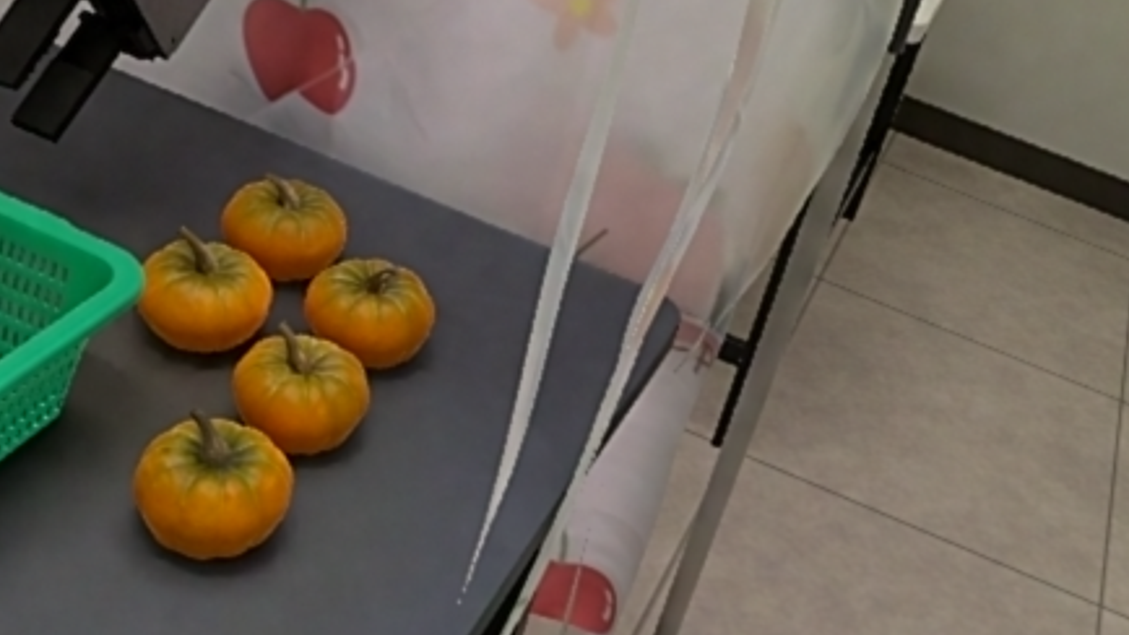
[request] Could you tell me the width of the orange pumpkin at (201,487), in centimeters? Tell me briefly.
[reply] The width of the orange pumpkin at (201,487) is 7.6 cm.
